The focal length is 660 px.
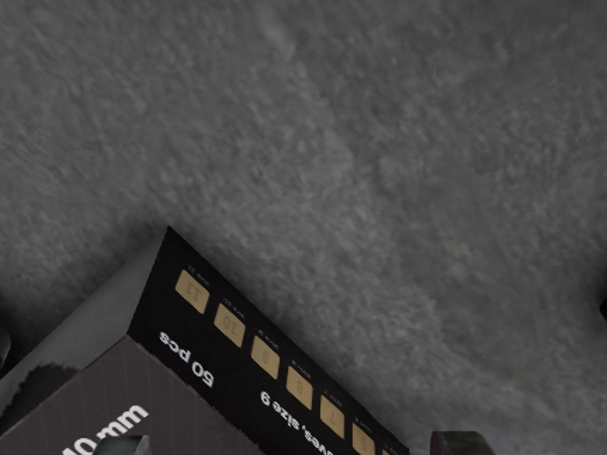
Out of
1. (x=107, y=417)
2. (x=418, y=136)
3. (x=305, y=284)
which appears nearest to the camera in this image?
(x=107, y=417)

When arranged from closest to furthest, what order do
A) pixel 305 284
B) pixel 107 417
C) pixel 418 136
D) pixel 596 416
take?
pixel 107 417
pixel 418 136
pixel 305 284
pixel 596 416

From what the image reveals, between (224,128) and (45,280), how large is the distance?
0.291ft

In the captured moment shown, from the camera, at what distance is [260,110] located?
0.202m

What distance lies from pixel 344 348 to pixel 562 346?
0.077 m

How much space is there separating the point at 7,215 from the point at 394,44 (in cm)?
14.0

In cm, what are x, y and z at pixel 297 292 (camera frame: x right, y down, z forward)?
(-0.2, 2.3, 23.2)

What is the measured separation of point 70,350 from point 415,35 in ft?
0.458

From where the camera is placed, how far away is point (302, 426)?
0.210 meters

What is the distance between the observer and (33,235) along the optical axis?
0.222 meters

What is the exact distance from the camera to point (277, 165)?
0.688ft

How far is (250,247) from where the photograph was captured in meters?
0.221

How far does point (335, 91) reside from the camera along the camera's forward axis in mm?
200

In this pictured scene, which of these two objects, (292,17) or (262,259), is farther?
(262,259)

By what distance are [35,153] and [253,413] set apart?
0.109 meters

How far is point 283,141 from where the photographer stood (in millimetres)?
207

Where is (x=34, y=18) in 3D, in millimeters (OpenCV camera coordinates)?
(-80, -62, 191)

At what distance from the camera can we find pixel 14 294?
0.235 meters

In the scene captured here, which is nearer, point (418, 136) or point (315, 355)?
point (418, 136)

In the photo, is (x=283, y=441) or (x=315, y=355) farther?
(x=315, y=355)

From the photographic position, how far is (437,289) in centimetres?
22.7

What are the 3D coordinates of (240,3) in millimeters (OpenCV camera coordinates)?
(-18, -64, 187)

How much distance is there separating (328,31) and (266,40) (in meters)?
0.018
